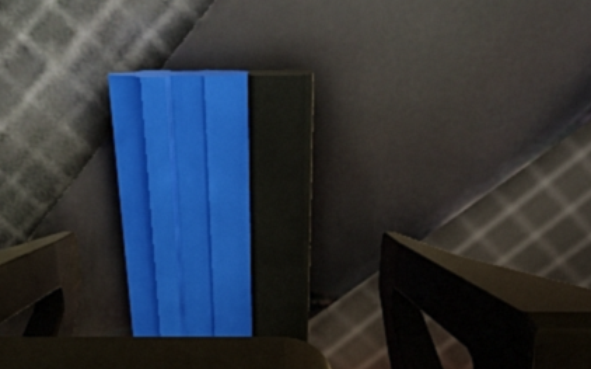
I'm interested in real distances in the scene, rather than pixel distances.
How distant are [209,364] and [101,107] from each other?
0.312 feet

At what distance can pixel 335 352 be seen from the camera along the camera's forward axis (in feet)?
0.619

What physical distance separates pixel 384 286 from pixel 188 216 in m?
0.046

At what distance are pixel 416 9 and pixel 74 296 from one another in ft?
0.311

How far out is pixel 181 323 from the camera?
0.558 ft

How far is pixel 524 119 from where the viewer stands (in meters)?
0.160

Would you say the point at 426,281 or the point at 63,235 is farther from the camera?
the point at 63,235

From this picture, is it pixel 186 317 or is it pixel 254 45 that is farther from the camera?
pixel 186 317

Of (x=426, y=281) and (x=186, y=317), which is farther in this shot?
(x=186, y=317)

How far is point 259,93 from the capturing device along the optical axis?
148mm

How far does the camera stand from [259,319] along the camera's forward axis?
6.73 inches

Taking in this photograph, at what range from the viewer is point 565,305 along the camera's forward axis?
0.296 feet

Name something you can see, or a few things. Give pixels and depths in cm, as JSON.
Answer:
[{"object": "blue black ridged block", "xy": [233, 194], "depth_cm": 15.8}]

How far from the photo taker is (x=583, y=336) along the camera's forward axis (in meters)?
0.084

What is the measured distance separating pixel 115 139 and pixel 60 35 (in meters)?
0.025

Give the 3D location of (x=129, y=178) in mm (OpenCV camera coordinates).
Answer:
(-36, -1, 156)

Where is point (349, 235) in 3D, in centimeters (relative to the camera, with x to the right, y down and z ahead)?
(1.3, 1.2, 17.0)

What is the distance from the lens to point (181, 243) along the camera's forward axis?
162 millimetres
